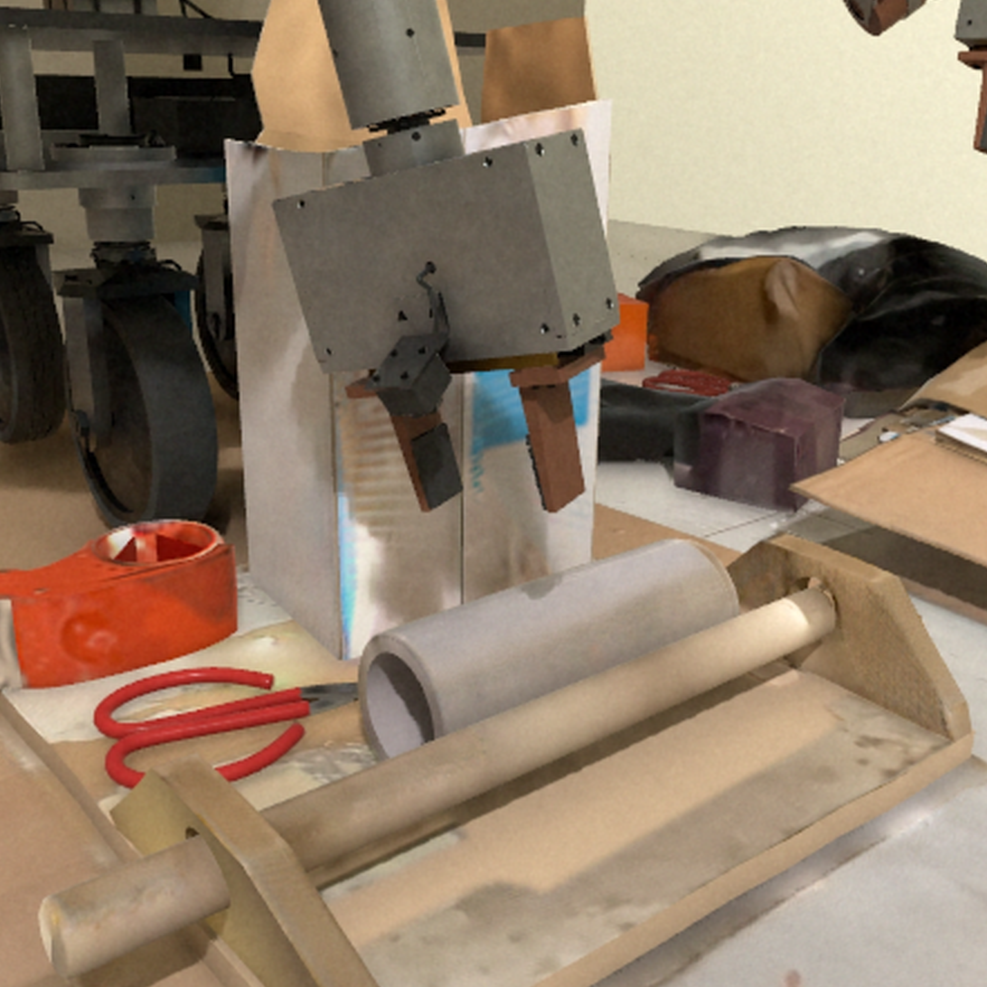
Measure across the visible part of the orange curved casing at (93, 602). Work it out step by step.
True size: about 8.1 cm
Edges: (80, 549), (112, 675)
Size in the image = sqrt((112 - 80)^2 + (675 - 549)^2) = 130 px
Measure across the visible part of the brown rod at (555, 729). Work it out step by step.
True size: about 3.0 cm
Edges: (541, 696), (566, 756)
Size in the image = sqrt((566 - 541)^2 + (756 - 696)^2) = 65 px
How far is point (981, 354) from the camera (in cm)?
107.2
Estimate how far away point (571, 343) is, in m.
0.461
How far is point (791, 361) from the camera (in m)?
1.392
